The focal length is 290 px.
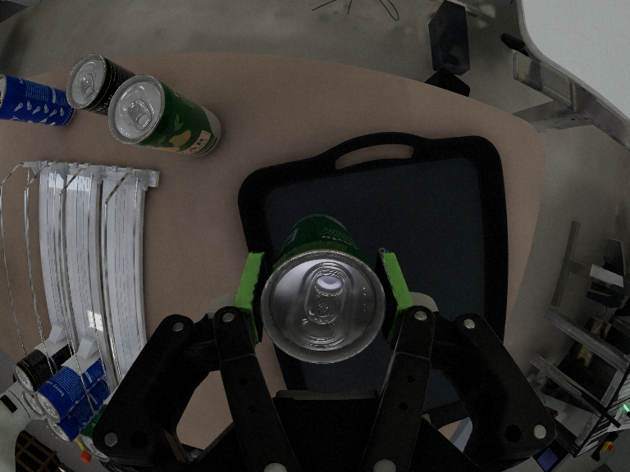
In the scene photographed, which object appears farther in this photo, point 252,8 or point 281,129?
point 252,8

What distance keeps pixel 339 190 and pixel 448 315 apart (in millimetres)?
205

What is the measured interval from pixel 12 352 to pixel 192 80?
2.398ft

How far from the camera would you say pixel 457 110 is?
0.282 m

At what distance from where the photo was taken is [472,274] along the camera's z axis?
31.4 centimetres

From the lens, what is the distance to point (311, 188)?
0.975 ft

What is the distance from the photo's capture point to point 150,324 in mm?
333

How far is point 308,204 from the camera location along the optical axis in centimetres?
30.0

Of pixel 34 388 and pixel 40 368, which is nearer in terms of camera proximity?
pixel 34 388

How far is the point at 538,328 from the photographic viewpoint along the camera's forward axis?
4.415ft

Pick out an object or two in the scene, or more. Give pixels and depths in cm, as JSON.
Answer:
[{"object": "green soda can", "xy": [327, 311], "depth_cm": 11.6}, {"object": "white can dispenser rack", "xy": [94, 204], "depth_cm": 29.3}, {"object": "blue water can", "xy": [58, 386], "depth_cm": 23.5}]

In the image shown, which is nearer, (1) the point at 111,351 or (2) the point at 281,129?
(2) the point at 281,129

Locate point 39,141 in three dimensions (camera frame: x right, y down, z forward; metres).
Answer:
(-0.427, -0.147, 0.284)

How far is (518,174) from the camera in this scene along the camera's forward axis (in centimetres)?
29.4

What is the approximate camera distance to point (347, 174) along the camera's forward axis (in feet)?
0.965

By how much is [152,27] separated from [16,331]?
146.7 centimetres

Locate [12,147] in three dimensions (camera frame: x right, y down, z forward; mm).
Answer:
(-524, -154, 283)

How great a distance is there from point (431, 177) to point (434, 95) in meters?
0.096
